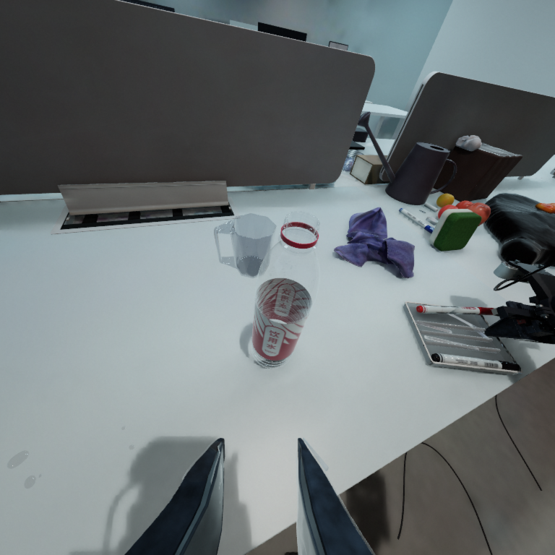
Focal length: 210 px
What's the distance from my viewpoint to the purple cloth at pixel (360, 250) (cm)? 48.6cm
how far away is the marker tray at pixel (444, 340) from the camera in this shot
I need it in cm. 37.1cm
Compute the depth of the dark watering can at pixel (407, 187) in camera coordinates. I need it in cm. 74.2cm
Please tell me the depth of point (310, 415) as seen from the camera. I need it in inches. 10.6in
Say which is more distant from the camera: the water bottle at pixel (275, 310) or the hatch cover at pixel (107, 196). the hatch cover
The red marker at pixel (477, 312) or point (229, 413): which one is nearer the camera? point (229, 413)
